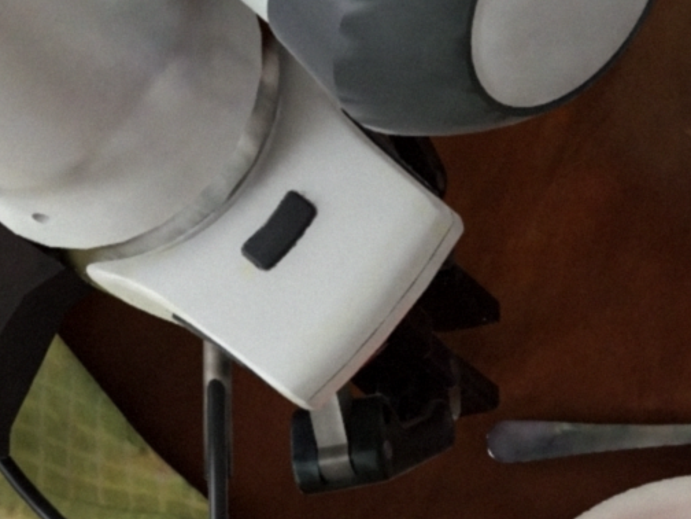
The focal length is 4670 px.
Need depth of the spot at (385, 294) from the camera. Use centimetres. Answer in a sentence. The estimated depth of the spot at (385, 294) from the camera is 116.9 cm.
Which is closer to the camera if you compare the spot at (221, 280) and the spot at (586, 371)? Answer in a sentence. Of the two, the spot at (221, 280) and the spot at (586, 371), the one nearest the camera is the spot at (221, 280).
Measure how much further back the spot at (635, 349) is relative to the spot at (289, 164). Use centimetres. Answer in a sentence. Subtracting the depth of the spot at (289, 164) from that of the spot at (635, 349) gives 26.2 cm.
